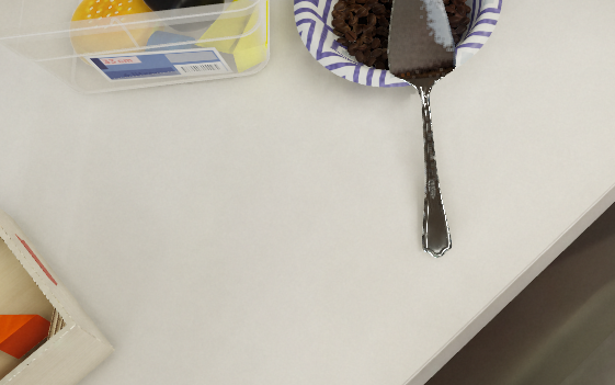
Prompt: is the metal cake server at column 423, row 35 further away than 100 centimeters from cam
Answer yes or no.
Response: No.

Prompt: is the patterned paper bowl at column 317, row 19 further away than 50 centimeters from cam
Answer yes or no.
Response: Yes.

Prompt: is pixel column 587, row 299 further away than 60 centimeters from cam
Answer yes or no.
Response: Yes.

